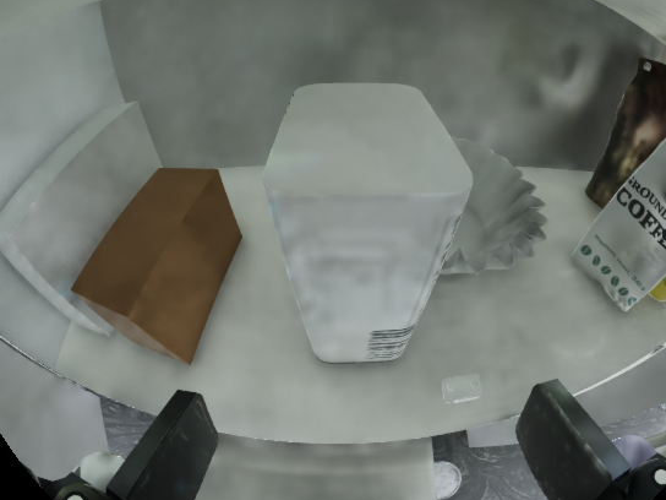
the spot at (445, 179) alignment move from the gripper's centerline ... 2.2 centimetres right, 6.1 centimetres up.
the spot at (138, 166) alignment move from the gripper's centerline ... 21.5 centimetres left, 7.8 centimetres up.
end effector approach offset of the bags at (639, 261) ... 8.6 centimetres.
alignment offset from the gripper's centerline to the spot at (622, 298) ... 25.2 centimetres right, 4.2 centimetres down.
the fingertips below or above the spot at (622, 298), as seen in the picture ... Below.
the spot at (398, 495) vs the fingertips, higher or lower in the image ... Lower.
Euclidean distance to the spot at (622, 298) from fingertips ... 27.5 centimetres.
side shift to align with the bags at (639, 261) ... 24.2 centimetres right.
